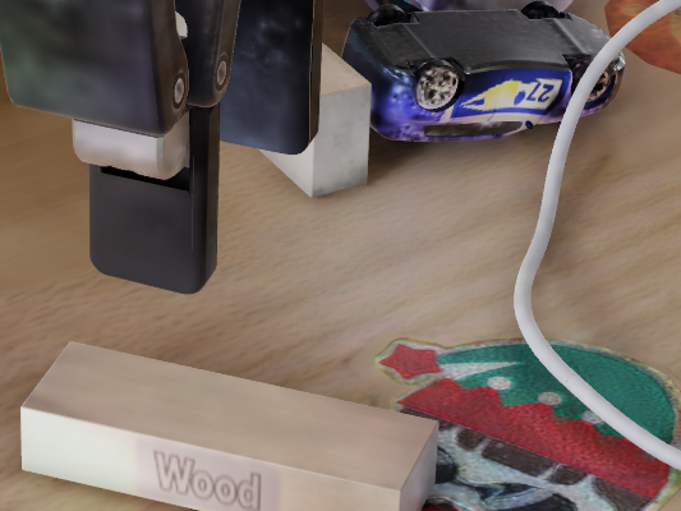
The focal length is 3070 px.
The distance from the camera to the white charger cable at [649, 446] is 597 mm.
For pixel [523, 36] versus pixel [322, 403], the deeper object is pixel [523, 36].
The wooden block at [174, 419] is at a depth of 581 mm.
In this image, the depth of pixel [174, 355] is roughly 627 mm.
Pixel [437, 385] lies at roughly 621 mm from the camera.
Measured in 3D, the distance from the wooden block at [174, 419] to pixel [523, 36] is 168 mm.
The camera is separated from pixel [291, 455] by 573 mm.
